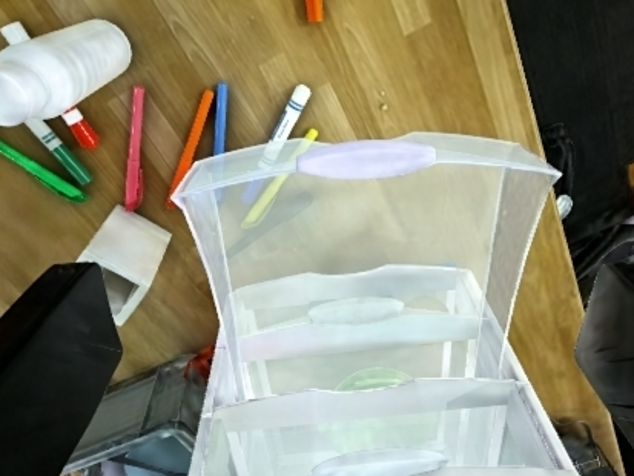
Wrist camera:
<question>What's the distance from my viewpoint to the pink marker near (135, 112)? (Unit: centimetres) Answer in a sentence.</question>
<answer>The pink marker near (135, 112) lies at roughly 45.8 centimeters from the camera.</answer>
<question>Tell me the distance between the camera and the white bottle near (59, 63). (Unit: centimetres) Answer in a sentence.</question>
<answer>Along the camera's viewing axis, the white bottle near (59, 63) is 31.4 centimeters out.</answer>
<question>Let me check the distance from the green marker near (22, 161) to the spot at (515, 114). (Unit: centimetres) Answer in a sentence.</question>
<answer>Between the green marker near (22, 161) and the spot at (515, 114), the distance is 50.4 centimeters.</answer>
